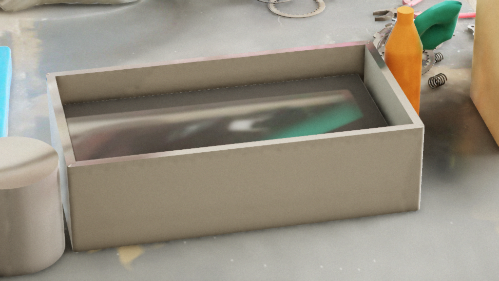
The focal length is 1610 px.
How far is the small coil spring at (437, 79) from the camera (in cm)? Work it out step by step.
True size ≈ 3.5 cm
Opposite edges: (428, 84), (446, 76)
Size in the image = √((446 - 428)² + (84 - 76)²) = 20 px
Depth = focal length · true size / size in the image = 1610 · 3.5 / 20 = 281.8 cm
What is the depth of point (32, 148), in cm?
237.9
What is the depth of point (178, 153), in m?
2.365
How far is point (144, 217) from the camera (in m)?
2.404
